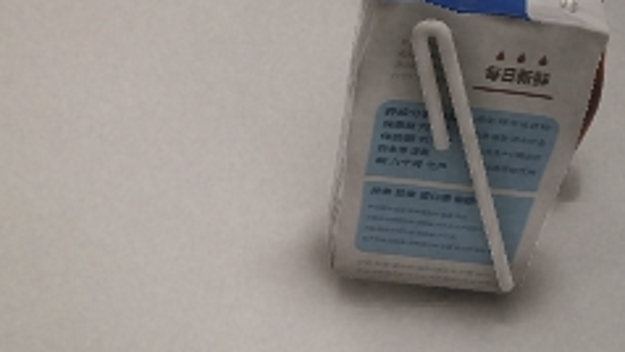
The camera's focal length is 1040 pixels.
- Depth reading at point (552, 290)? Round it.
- 35 cm
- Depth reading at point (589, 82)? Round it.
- 28 cm
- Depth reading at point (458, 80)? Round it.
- 28 cm
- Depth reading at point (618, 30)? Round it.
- 47 cm
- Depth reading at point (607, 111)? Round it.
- 42 cm
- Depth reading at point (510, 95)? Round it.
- 29 cm
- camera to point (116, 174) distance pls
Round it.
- 37 cm
